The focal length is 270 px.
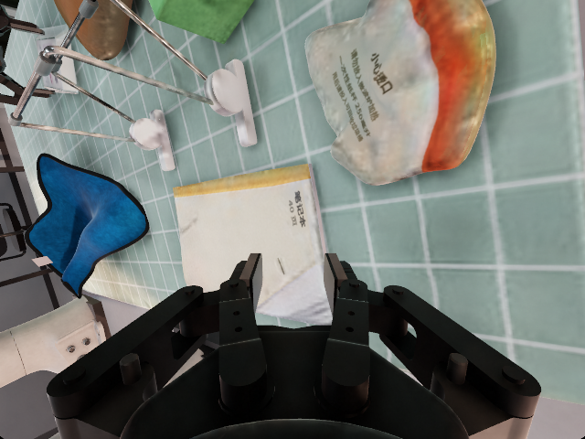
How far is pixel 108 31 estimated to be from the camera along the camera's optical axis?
304 mm

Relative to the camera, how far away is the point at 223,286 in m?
0.123

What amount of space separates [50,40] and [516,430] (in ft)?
2.189

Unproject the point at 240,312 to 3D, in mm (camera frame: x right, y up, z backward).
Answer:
(-18, -33, -95)

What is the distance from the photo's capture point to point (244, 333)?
3.33 inches

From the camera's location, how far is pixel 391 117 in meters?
0.151

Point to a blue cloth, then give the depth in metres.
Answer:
(67, 227), 0.552 metres

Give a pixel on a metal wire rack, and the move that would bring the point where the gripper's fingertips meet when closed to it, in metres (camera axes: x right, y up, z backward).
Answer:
(233, 86), offset (-0.050, 0.143, -0.060)

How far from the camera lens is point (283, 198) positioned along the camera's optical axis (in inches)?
9.28

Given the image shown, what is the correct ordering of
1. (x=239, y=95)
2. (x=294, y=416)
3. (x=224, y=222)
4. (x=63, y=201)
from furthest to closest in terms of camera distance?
(x=63, y=201)
(x=224, y=222)
(x=239, y=95)
(x=294, y=416)

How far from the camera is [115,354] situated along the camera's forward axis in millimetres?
83

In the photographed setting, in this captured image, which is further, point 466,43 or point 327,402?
point 466,43

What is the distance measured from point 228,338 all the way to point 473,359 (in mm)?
74

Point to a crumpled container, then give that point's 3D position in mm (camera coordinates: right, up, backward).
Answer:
(397, 106), at (57, 62, -146)

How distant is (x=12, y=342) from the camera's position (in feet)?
1.868

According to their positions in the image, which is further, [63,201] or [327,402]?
[63,201]

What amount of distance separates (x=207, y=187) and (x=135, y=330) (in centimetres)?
21.9

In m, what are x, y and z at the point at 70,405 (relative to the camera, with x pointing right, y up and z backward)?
(-0.058, -0.049, -0.070)

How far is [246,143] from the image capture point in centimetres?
23.9

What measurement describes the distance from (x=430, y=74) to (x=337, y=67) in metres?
0.054
